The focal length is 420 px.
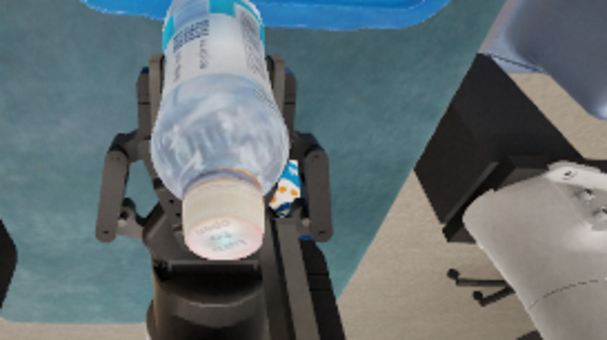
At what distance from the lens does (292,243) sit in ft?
0.356

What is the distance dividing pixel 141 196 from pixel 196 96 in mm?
449

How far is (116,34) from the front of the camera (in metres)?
0.371

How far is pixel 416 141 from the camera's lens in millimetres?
575

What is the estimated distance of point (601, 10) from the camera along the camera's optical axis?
22.00 inches

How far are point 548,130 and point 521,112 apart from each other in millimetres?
43

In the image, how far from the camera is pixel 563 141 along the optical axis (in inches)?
28.15

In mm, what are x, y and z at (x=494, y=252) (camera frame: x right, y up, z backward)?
(223, -107, -650)

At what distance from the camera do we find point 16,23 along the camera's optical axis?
0.335 m

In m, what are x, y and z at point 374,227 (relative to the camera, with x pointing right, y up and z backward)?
(0.082, -0.088, -0.709)

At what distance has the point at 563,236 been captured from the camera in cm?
59.5

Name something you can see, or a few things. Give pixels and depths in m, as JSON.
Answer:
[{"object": "clear water bottle", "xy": [239, 112], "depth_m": 0.155}]

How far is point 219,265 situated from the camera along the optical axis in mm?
241

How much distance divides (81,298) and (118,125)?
18.83 inches
